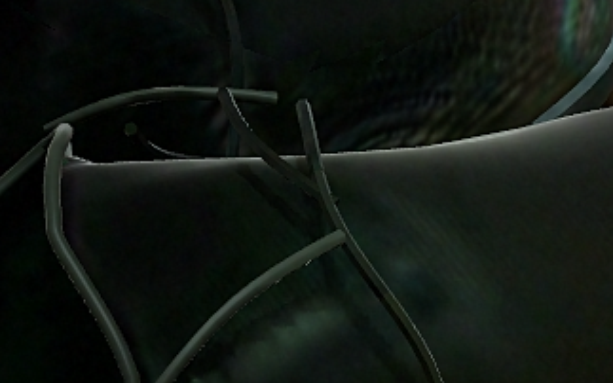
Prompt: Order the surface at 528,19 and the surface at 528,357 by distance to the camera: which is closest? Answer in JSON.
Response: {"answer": "surface at 528,357"}

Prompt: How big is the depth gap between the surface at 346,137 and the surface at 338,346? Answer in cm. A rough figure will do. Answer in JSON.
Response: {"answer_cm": 9}

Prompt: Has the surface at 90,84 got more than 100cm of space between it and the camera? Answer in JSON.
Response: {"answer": false}

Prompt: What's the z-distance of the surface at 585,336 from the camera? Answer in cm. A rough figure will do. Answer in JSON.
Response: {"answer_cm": 48}

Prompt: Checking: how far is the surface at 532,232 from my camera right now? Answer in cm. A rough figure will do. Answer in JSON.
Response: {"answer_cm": 48}

